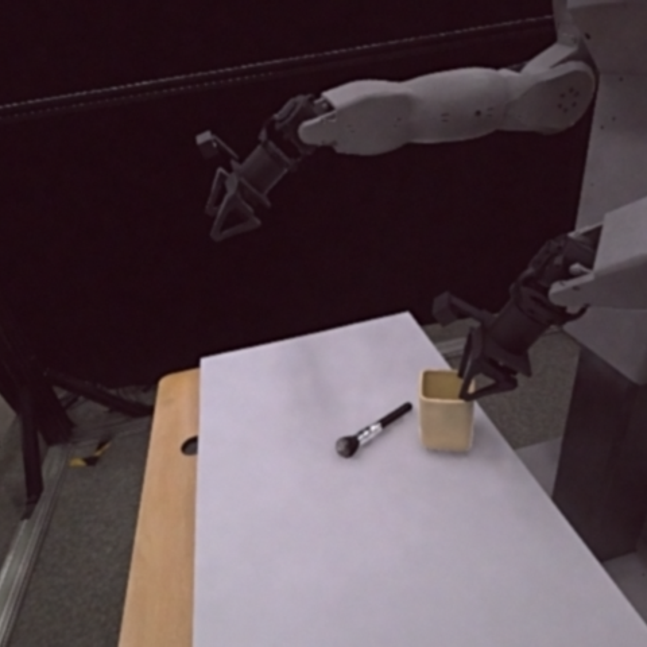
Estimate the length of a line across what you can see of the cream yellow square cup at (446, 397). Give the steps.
Physical size ≈ 12.6 cm
Edge pixels: (446, 369), (446, 449)
Size in the image = 449 − 369 = 80 px
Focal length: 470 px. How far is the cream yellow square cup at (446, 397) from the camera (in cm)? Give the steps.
Depth = focal length × physical size ÷ size in the image = 470 × 12.6 ÷ 80 = 74.0 cm
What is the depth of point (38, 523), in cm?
146.3
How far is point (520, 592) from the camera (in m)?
0.554
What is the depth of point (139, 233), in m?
1.635
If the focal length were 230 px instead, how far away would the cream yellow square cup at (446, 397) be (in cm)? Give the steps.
Depth = focal length × physical size ÷ size in the image = 230 × 12.6 ÷ 80 = 36.2 cm
